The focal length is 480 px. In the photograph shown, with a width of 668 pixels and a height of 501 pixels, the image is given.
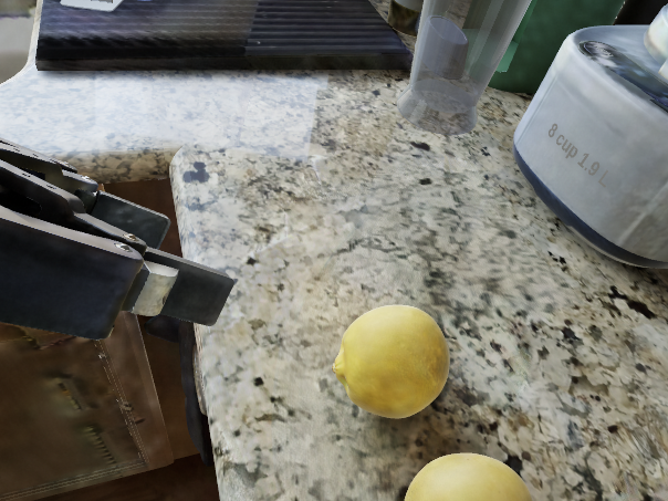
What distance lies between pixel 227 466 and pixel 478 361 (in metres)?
0.171

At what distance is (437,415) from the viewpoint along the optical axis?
29.0cm

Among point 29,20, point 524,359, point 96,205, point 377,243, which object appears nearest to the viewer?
point 96,205

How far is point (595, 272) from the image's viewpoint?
0.396m

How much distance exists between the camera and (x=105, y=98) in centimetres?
45.3

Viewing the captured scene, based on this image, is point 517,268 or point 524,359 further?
point 517,268

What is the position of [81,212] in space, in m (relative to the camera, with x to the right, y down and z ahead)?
(-0.085, -0.013, 0.165)

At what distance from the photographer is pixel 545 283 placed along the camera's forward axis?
0.379 metres

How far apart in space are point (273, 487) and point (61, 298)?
6.50 inches

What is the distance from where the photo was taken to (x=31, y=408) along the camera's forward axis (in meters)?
0.696

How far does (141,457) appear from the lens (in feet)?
3.035

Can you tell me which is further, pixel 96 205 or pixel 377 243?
pixel 377 243

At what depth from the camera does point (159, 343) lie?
68.6 cm

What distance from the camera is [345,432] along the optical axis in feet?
0.901

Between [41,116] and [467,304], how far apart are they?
0.388 meters

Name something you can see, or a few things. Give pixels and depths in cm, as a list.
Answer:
- translucent cup (432, 95): 48.1 cm
- yellow lemon (377, 376): 24.6 cm

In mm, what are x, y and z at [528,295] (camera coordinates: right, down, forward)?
(149, 35, 367)

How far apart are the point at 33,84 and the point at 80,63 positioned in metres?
0.047
